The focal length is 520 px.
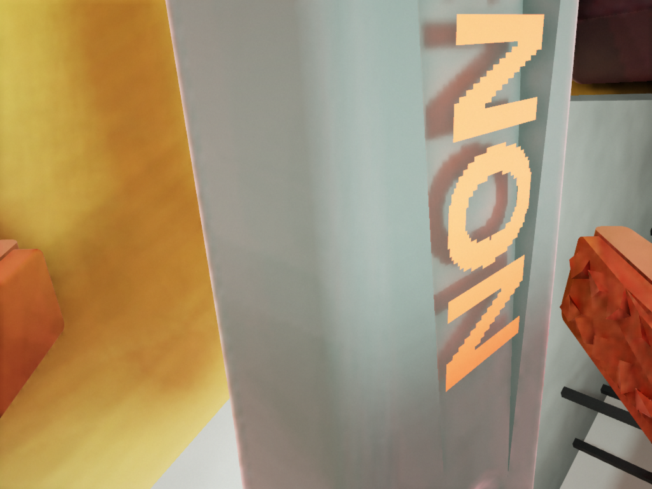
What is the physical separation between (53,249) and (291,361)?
0.09 metres

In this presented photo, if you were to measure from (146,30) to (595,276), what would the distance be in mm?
97

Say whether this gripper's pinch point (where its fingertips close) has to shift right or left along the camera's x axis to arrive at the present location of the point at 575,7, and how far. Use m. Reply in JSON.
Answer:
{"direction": "right", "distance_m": 0.022}

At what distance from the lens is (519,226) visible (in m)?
0.04

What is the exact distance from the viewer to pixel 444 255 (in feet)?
0.13

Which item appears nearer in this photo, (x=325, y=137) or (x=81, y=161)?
(x=325, y=137)

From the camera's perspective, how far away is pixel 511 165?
0.128 ft

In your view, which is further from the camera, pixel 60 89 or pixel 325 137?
pixel 60 89

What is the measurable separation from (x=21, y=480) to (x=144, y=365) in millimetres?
33

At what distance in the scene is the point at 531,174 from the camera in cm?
4.4

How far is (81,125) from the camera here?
0.10m

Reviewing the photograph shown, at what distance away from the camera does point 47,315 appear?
0.06 m

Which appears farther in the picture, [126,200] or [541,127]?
[126,200]

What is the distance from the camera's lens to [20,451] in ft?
0.35

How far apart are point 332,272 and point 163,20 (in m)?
0.10

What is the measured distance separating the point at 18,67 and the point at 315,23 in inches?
3.51

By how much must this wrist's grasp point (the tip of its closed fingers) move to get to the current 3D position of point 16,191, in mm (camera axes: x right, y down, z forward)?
(-56, -15, 31)

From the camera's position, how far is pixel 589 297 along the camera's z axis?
2.42 inches

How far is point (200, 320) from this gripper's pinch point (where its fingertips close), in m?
0.07

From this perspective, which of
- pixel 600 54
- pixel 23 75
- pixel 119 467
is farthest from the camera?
pixel 119 467

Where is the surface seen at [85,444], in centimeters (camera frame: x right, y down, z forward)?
(-5.5, 4.5, 11.7)

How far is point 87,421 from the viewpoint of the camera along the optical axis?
0.382 ft

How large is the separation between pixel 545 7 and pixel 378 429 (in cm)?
3.4

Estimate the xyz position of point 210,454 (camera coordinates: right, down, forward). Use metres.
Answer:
(-0.247, 0.448, 1.101)

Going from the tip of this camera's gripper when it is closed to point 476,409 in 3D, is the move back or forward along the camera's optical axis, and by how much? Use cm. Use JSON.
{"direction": "back", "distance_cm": 2.1}

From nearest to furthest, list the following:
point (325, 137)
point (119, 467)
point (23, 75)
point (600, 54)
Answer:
point (325, 137), point (600, 54), point (23, 75), point (119, 467)

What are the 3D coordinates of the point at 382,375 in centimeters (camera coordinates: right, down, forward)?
(0.4, 0.9, 3.4)
